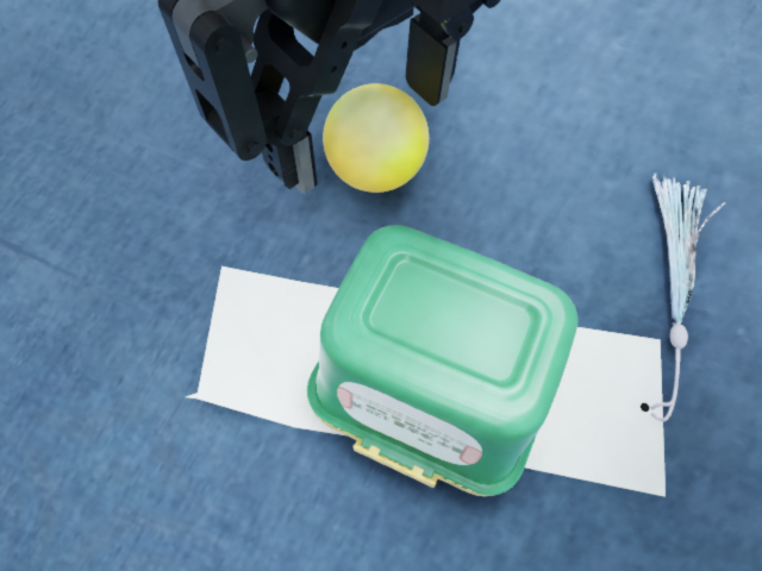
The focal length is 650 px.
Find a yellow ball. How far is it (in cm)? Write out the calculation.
Position in the image: (386, 155)
Edge pixels: (338, 100), (414, 176)
Apparent size = √((414 - 338)² + (176 - 100)²) = 107 px
Physical size ≈ 4.8 cm
Depth = focal length × physical size / apparent size = 650 × 4.8 / 107 = 29.2 cm
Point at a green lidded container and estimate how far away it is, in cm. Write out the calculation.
Position in the image: (389, 357)
Edge pixels: (327, 311), (551, 407)
Apparent size = √((551 - 327)² + (407 - 311)²) = 244 px
Physical size ≈ 7.7 cm
Depth = focal length × physical size / apparent size = 650 × 7.7 / 244 = 20.5 cm
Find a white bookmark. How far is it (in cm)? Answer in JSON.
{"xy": [601, 380], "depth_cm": 28.2}
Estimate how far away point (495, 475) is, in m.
0.236
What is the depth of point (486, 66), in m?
0.361
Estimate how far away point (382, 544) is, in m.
0.252
